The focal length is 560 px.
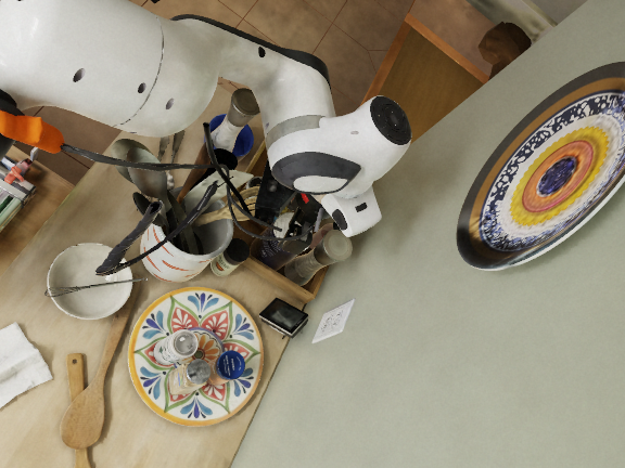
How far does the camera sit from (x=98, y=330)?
1.031 metres

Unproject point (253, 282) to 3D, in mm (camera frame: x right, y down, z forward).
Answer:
(-127, 104, 1205)

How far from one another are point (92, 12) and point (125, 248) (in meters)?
0.280

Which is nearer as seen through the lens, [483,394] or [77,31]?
[77,31]

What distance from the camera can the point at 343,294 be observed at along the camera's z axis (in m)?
1.072

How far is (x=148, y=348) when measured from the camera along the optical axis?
1.048 m

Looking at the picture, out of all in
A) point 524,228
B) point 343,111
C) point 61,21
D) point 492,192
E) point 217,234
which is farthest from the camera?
point 343,111

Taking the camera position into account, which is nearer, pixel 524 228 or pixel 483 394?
pixel 483 394

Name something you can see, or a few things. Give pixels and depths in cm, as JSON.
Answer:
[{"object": "wooden turner", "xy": [77, 374], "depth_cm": 98.5}, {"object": "white spice shaker", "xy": [164, 353], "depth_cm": 100.0}, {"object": "wooden spoon", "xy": [78, 429], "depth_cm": 95.1}]

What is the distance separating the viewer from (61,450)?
94.1cm

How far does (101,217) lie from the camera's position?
1.106m

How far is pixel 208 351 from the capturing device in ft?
3.625

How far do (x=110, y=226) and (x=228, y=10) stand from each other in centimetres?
185.3

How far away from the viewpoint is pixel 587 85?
66.7 cm

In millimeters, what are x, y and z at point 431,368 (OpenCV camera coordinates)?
(138, 157, 652)

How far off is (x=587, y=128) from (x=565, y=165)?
0.050 metres

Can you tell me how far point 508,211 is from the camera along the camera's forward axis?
27.12 inches

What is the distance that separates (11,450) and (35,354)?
0.506 feet
